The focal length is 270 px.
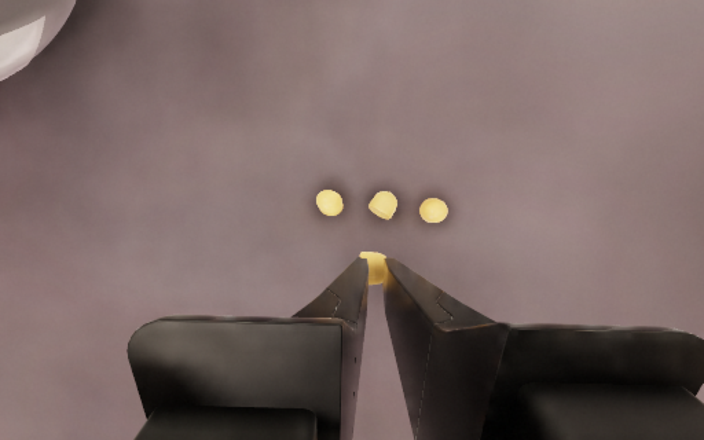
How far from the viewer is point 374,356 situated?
0.503 feet

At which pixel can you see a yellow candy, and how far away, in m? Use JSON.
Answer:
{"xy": [373, 279], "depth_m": 0.105}

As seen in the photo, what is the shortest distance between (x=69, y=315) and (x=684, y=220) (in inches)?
13.42

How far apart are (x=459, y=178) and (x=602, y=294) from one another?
0.10 metres

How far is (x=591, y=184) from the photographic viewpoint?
0.482ft

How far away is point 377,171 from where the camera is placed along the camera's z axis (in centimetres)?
14.8

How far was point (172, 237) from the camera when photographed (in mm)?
151

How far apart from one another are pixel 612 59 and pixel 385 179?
133mm

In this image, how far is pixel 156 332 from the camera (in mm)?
36

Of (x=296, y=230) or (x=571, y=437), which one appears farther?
(x=296, y=230)

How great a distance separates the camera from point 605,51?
14.3 centimetres

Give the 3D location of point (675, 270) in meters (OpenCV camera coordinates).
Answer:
(0.175, 0.027, 0.149)

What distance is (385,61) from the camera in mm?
145

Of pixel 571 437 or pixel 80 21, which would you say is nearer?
pixel 571 437

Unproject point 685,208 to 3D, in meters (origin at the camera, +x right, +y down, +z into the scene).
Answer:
(0.178, -0.006, 0.147)

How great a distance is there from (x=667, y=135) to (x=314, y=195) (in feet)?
0.62

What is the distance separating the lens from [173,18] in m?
0.14
